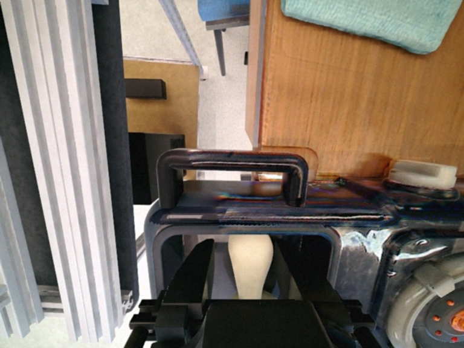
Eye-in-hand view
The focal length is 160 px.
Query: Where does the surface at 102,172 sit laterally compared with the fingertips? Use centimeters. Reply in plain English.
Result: The lateral move that lines the hand up with the surface at 102,172 is 11.5 centimeters to the left.
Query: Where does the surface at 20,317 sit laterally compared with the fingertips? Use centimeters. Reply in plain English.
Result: The lateral move that lines the hand up with the surface at 20,317 is 21.0 centimeters to the left.
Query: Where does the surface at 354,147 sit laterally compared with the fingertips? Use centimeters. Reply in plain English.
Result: The lateral move that lines the hand up with the surface at 354,147 is 8.2 centimeters to the right.
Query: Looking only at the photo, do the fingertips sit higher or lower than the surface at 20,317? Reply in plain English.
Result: In the photo, the fingertips appear higher than the surface at 20,317.
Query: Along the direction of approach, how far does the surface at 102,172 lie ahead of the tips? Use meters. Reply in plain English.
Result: Looking down the gripper's axis, the fingertips are behind the surface at 102,172 by 0.033 meters.
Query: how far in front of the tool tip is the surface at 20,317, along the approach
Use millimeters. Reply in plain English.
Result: Looking down the gripper's axis, the fingertips are behind the surface at 20,317 by 21 millimeters.
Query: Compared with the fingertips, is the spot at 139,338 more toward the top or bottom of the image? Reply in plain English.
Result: The spot at 139,338 is nearer the bottom of the image than the fingertips.
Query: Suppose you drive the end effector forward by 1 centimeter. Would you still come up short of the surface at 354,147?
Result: yes
